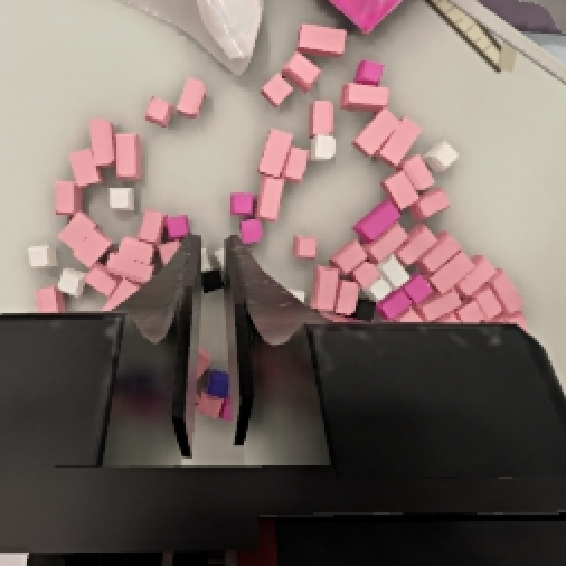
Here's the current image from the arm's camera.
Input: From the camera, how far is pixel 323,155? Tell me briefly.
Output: 16.4 cm from the camera.
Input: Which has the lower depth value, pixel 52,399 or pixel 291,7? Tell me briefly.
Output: pixel 52,399
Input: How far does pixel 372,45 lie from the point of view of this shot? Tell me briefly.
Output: It's about 16.9 cm away.
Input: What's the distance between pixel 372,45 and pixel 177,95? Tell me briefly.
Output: 7.7 cm or so.
